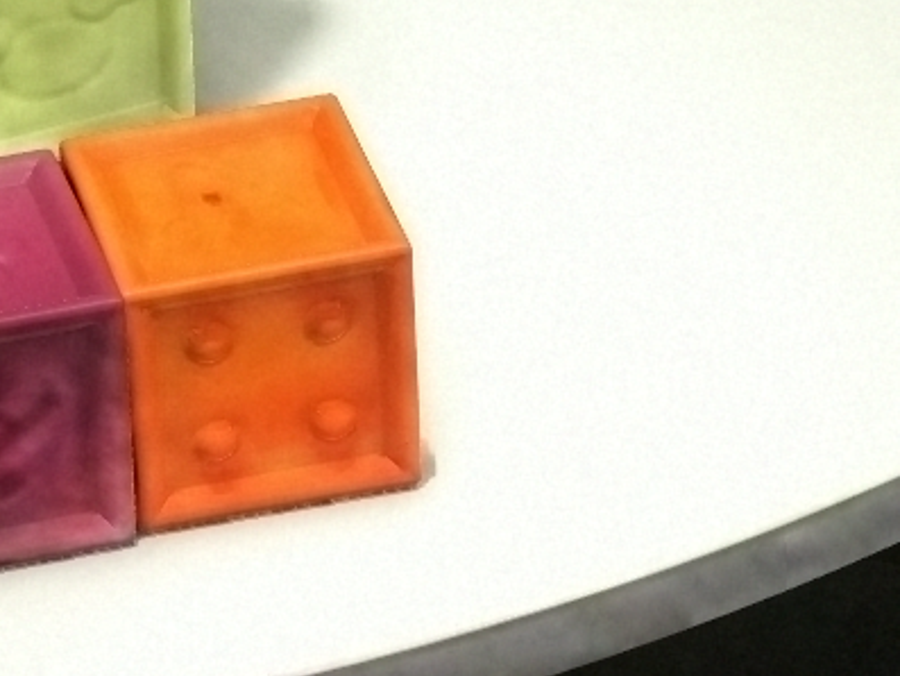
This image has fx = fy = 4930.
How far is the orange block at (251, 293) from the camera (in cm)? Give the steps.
True size: about 7.5 cm
Edge pixels: (219, 111), (289, 505)
Apparent size = sqrt((289 - 219)^2 + (505 - 111)^2) = 400 px
Depth = focal length * true size / apparent size = 4930 * 7.5 / 400 = 92.4 cm
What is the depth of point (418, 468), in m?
0.906
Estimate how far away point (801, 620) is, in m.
2.065
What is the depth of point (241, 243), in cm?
88.7
